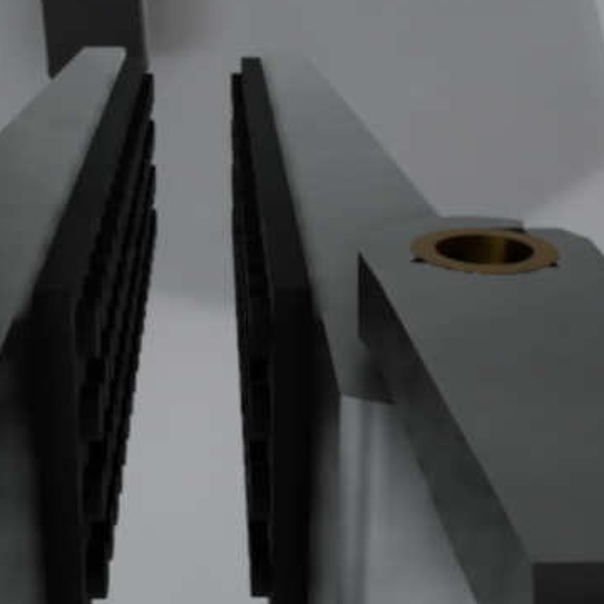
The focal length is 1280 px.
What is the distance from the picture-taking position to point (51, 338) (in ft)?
0.21

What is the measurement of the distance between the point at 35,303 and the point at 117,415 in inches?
0.73

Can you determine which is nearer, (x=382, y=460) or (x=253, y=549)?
(x=382, y=460)

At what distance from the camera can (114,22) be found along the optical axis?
0.18 meters

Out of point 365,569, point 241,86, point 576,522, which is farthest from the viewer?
point 241,86

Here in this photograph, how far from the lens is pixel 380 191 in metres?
0.08

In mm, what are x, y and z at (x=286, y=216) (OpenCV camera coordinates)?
(-1, -5, 77)

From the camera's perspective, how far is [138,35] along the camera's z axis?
18.1 cm

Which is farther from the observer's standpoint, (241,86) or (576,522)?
(241,86)

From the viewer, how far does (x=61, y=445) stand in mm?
66

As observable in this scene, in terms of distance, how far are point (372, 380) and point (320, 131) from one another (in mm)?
46

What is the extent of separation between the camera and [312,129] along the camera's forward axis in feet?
0.31

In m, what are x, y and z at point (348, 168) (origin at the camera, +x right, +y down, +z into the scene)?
(0.003, -0.009, 0.084)

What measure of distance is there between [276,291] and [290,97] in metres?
0.04

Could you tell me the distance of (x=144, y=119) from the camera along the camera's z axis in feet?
0.37

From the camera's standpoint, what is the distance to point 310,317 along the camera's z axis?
0.211ft

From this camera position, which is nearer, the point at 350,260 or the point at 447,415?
the point at 447,415

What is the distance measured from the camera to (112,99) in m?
0.11

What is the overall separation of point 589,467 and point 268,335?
0.03 m

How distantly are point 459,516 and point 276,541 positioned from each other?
32 millimetres

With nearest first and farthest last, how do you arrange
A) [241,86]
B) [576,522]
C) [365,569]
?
[576,522] → [365,569] → [241,86]

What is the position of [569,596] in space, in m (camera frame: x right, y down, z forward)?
(0.006, 0.007, 0.031)
